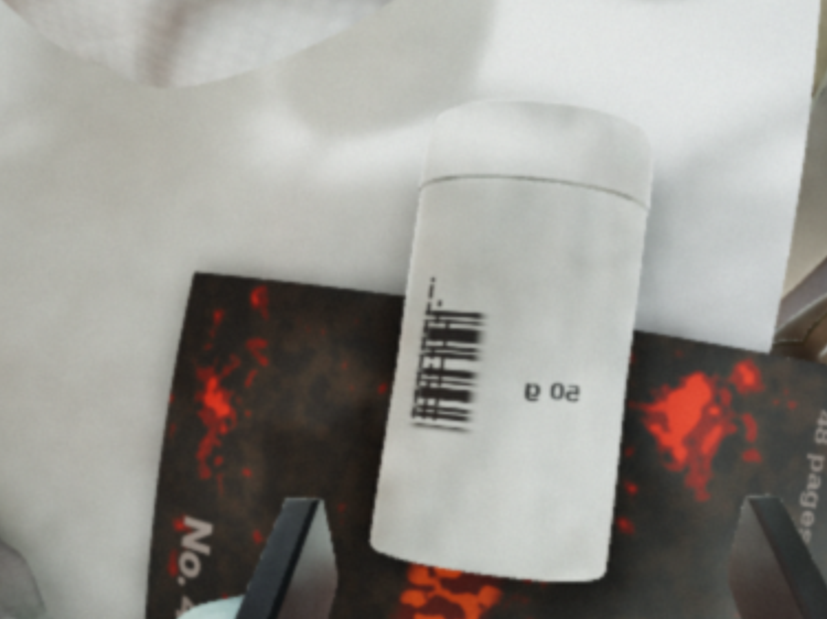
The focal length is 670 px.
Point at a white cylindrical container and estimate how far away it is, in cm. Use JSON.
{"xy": [528, 357], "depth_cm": 14.5}
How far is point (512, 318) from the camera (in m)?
0.15
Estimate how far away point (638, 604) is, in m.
0.17
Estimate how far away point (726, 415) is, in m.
0.17
